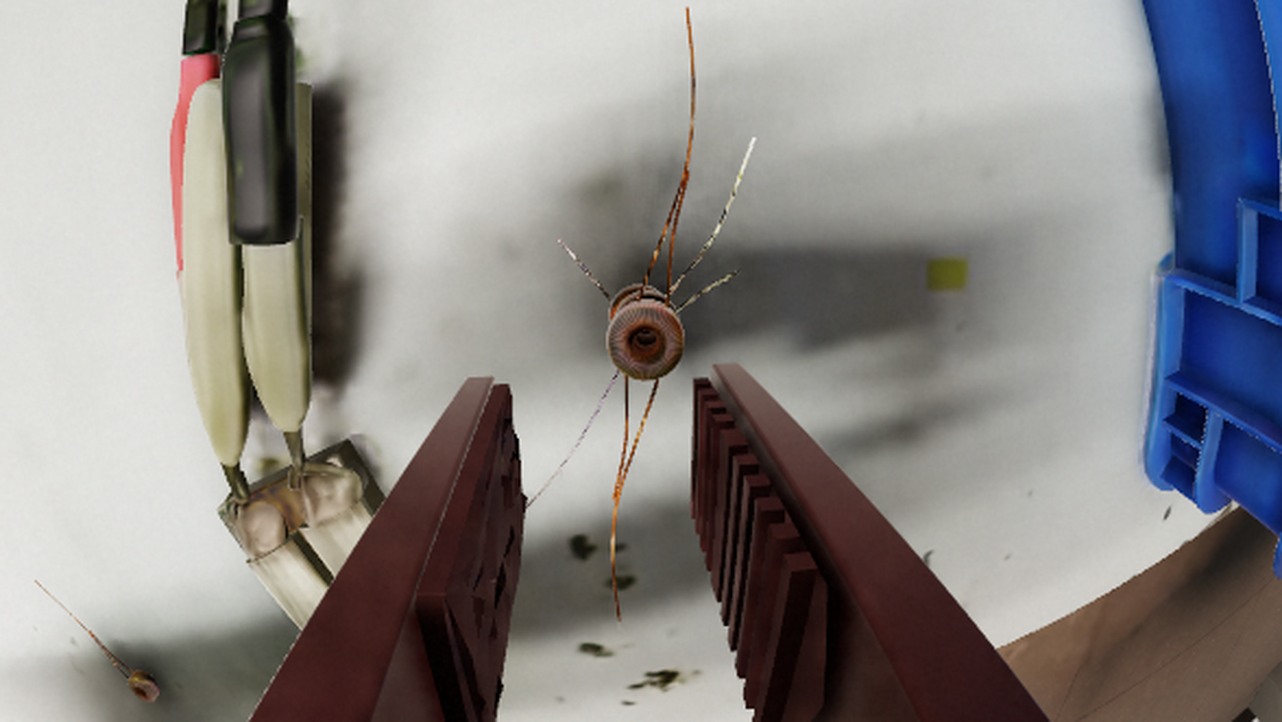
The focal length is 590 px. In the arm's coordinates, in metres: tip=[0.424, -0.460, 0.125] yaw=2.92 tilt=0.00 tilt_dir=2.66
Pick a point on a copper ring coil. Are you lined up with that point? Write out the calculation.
Copper ring coil: pixel (663, 363)
Going straight down, the gripper lands at: (595, 349)
Error right in the picture ≈ 0.010 m
Error up in the picture ≈ 0.005 m, ignoring height (the point only appears below the landing spot because of the viewpoint)
Picture right, in the arm's axes = (cos(yaw), sin(yaw)) = (cos(2.92), sin(2.92)) = (-0.976, 0.220)
Picture up, in the arm's axes = (-sin(yaw), cos(yaw)) = (-0.220, -0.976)
Move = error right * picture right + error up * picture up = 0.010 * (-0.976, 0.220) + 0.005 * (-0.220, -0.976) = (-0.011, -0.003) m
Goal = tip + move = (0.424, -0.460) + (-0.011, -0.003) = (0.413, -0.463) m
Length of the move = sqrt((-0.011)^2 + (-0.003)^2) = 0.011 m
Lined up (within 0.02 m)? 0.011 < 0.02, so yes
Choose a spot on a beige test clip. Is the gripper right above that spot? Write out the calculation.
Beige test clip: pixel (206, 177)
Going straight down, the gripper lands at: (595, 349)
Error right in the picture ≈ -0.067 m
Error up in the picture ≈ 0.045 m
Picture right, in the arm's axes = (cos(yaw), sin(yaw)) = (cos(2.92), sin(2.92)) = (-0.976, 0.220)
Picture up, in the arm's axes = (-sin(yaw), cos(yaw)) = (-0.220, -0.976)
Move = error right * picture right + error up * picture up = -0.067 * (-0.976, 0.220) + 0.045 * (-0.220, -0.976) = (0.055, -0.059) m
Goal = tip + move = (0.424, -0.460) + (0.055, -0.059) = (0.479, -0.519) m
Length of the move = sqrt(0.055^2 + (-0.059)^2) = 0.081 m
Lined up (within 0.02 m)? 0.081 >= 0.02, so no
